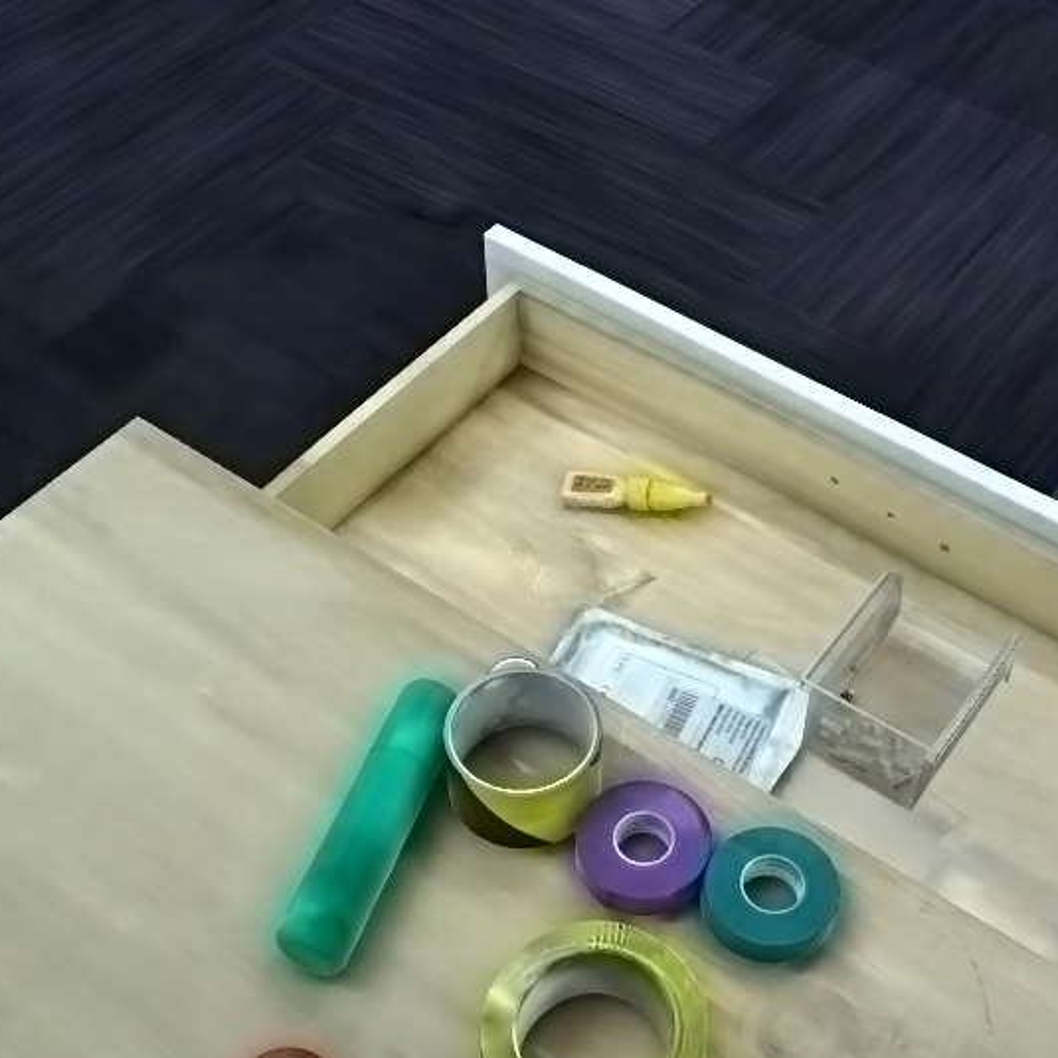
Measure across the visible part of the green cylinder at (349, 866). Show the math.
Physical size ≈ 17.4 cm
Edges: (300, 966), (442, 682)
Size in pixels = √((442 - 300)² + (966 - 682)²) = 318 px
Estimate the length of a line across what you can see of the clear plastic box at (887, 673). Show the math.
Physical size ≈ 10.9 cm
Edges: (834, 633), (964, 731)
Size in pixels = √((964 - 834)² + (731 - 633)²) = 163 px
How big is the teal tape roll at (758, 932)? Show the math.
Physical size ≈ 7.4 cm
Edges: (753, 960), (787, 828)
Size in pixels = √((787 - 753)² + (960 - 828)²) = 136 px
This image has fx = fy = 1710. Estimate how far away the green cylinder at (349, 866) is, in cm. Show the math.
Distance from the camera = focal length × physical size / size in pixels = 1710 × 17.4 / 318 = 93.6 cm
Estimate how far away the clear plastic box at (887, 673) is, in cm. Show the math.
Distance from the camera = focal length × physical size / size in pixels = 1710 × 10.9 / 163 = 114.3 cm
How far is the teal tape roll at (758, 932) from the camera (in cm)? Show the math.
Distance from the camera = focal length × physical size / size in pixels = 1710 × 7.4 / 136 = 93.0 cm
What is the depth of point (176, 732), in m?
0.982
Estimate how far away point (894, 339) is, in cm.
252.4
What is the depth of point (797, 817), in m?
0.959
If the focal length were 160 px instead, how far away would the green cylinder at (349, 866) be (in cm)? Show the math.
Distance from the camera = focal length × physical size / size in pixels = 160 × 17.4 / 318 = 8.8 cm
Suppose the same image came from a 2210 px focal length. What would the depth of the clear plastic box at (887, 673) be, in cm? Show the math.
Distance from the camera = focal length × physical size / size in pixels = 2210 × 10.9 / 163 = 147.8 cm
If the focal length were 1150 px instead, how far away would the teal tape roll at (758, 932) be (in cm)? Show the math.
Distance from the camera = focal length × physical size / size in pixels = 1150 × 7.4 / 136 = 62.6 cm
